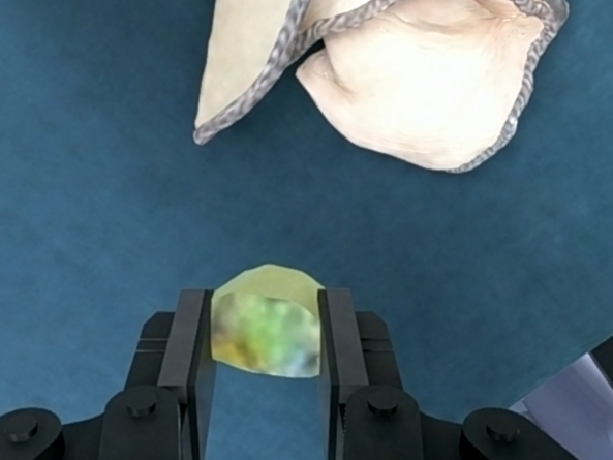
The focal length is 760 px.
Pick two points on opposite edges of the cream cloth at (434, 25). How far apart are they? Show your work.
Actual span ≈ 13.7 cm
Endpoints: (216, 1), (552, 39)
Apparent span = sqrt((552 - 216)^2 + (39 - 1)^2) = 338 px
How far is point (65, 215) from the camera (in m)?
0.352
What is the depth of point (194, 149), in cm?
33.8
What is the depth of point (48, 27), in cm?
31.1
